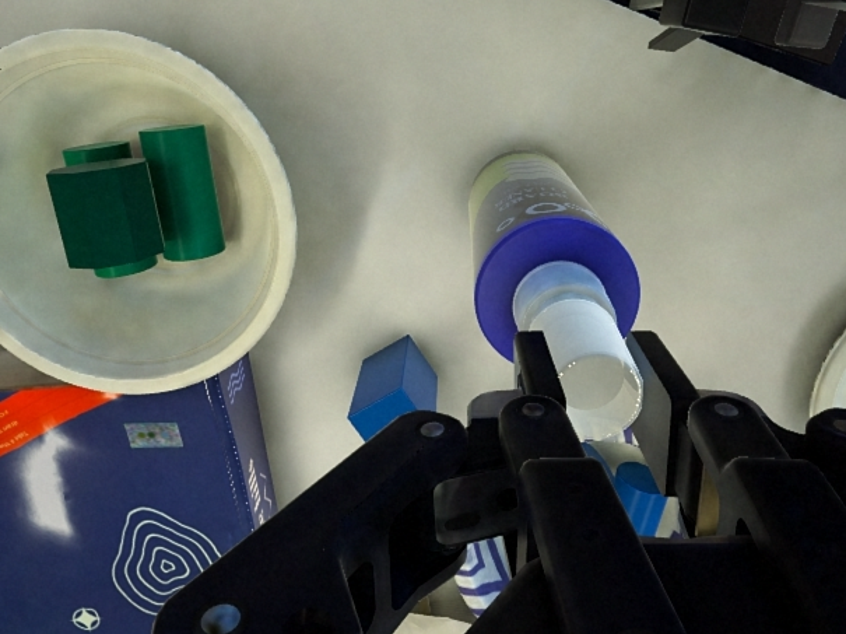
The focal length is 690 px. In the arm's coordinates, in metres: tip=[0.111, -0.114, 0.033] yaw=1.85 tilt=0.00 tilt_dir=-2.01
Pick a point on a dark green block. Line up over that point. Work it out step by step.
Dark green block: at (113, 195)
Where the gripper would land: (574, 346)
Offset right in the picture ≈ -0.168 m
Offset up in the picture ≈ 0.019 m
Picture right, in the arm's axes = (cos(yaw), sin(yaw)) = (cos(1.85), sin(1.85)) = (-0.276, 0.961)
Picture up, in the arm's axes = (-sin(yaw), cos(yaw)) = (-0.961, -0.276)
Move = offset right * picture right + offset up * picture up = -0.168 * (-0.276, 0.961) + 0.019 * (-0.961, -0.276) = (0.028, -0.167) m
Goal = tip + move = (0.111, -0.114) + (0.028, -0.167) = (0.139, -0.281) m
Length of the move = sqrt(0.028^2 + (-0.167)^2) = 0.169 m
Already lined up (within 0.02 m)? 0.169 >= 0.02, so no
